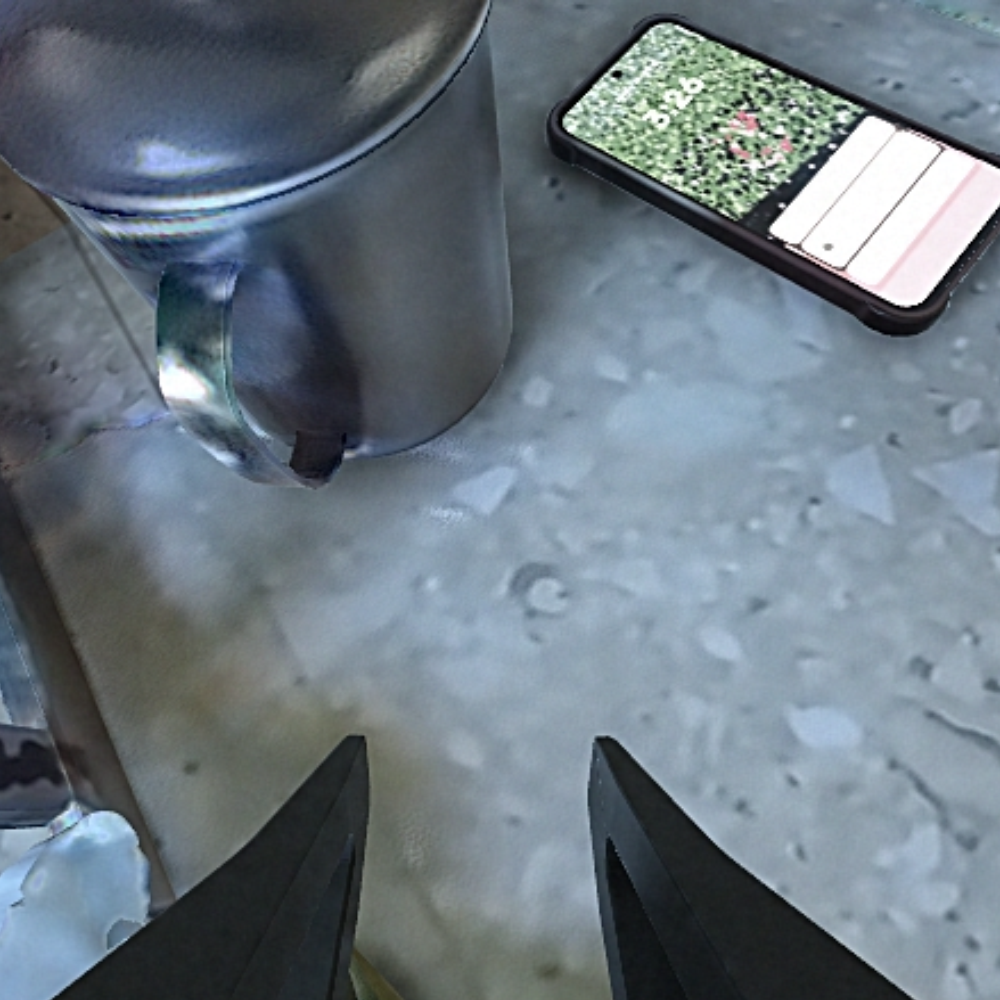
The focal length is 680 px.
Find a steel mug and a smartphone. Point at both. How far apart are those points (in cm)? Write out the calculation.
Steel mug: at (351, 324), depth ≈ 17.5 cm
Smartphone: at (746, 176), depth ≈ 25.7 cm
Offset in the image plane ≈ 15.9 cm
Depth offset = 25.7 − 17.5 = 8.2 cm
Distance = √(offset in the image plane² + depth offset²) = √(15.9² + 8.2²) = 17.9 cm
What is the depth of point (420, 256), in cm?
16.8
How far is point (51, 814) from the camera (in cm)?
18.7
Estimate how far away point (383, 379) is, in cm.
20.0
